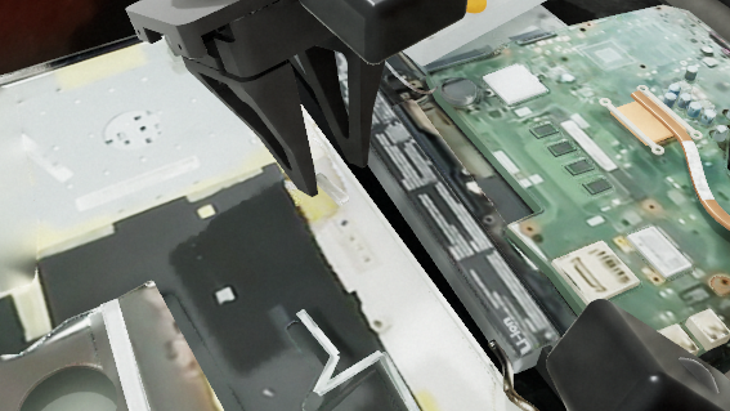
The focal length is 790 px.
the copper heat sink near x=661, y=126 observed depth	40.5 cm
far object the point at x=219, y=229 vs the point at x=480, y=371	the point at x=219, y=229
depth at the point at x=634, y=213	36.9 cm
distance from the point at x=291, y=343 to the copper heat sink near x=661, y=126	22.0 cm
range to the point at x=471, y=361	32.4 cm
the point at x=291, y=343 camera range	33.2 cm
